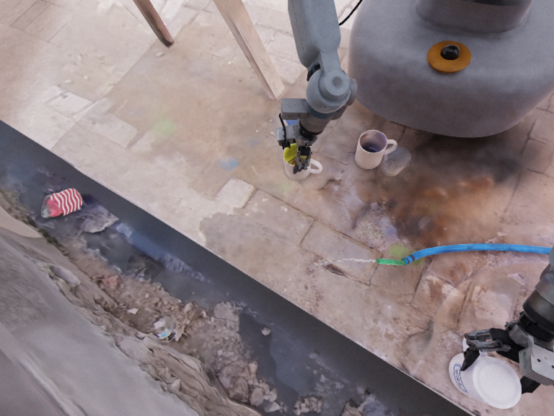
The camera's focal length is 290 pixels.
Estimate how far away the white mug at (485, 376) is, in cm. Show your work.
True size: about 8.7 cm
Edges: (477, 399), (494, 357)
Size in the image = sqrt((494 - 477)^2 + (399 - 357)^2) = 45 px
Distance = focal length * true size / size in the image = 290 * 8.7 / 45 = 56.1 cm
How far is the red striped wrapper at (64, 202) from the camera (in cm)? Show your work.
True size: about 20.4 cm
Edges: (41, 209), (80, 198)
Size in the image = sqrt((80 - 41)^2 + (209 - 198)^2) = 41 px
Distance = focal length * true size / size in the image = 290 * 20.4 / 41 = 144.3 cm
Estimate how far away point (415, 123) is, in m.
0.843
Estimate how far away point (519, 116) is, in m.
0.747
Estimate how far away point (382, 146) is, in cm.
88.3
